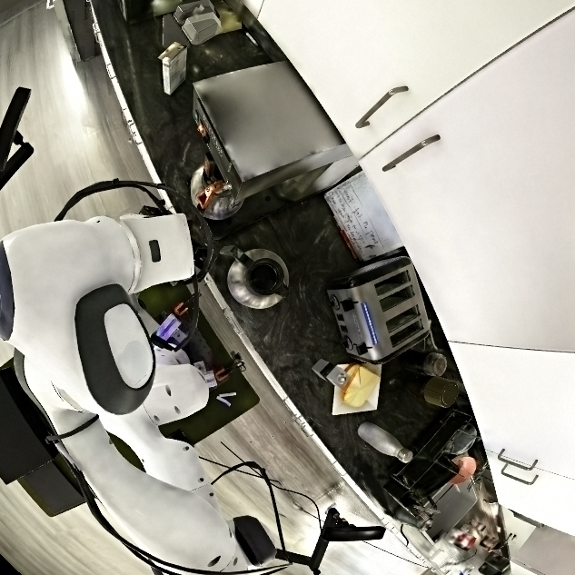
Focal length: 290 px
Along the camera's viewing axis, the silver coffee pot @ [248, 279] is 70 cm out.
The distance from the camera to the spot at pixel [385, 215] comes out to 83 cm.
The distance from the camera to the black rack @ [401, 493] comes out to 84 cm.
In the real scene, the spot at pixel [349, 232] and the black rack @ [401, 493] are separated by 101 cm, point to point.
